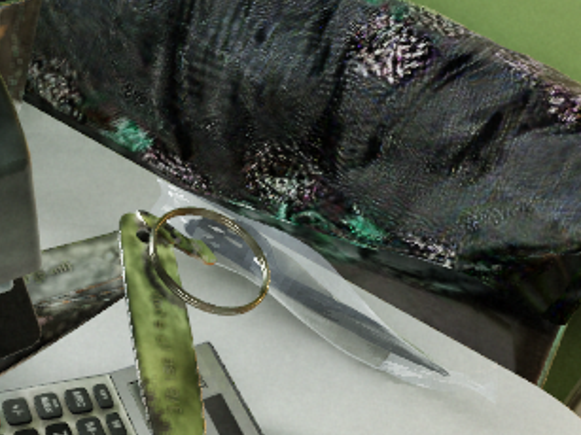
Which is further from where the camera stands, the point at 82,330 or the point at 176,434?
the point at 82,330

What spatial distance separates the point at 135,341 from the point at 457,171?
0.773 metres

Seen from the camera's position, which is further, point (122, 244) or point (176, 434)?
point (122, 244)

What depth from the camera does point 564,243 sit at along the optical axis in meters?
0.846

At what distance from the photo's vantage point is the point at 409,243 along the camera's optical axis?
3.185ft

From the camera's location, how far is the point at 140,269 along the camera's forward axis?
0.206m

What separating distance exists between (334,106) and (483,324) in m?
0.272

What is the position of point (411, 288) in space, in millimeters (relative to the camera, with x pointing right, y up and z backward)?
(126, -74, -981)

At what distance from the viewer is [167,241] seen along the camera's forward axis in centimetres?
21.5

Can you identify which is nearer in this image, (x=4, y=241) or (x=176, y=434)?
(x=4, y=241)

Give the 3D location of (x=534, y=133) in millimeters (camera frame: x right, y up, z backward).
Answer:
(229, 79, -898)

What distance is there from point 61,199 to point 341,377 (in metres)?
0.200

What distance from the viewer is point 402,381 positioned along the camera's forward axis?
1.722 feet

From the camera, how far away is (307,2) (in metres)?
0.994

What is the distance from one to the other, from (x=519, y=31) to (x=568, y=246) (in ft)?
1.031

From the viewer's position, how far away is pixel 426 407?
1.685 ft

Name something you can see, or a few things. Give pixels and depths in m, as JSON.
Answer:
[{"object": "dark floral cushion", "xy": [368, 82], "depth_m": 0.960}, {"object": "metal spoons", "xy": [146, 256], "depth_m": 0.210}]

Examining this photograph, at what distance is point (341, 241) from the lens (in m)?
1.011
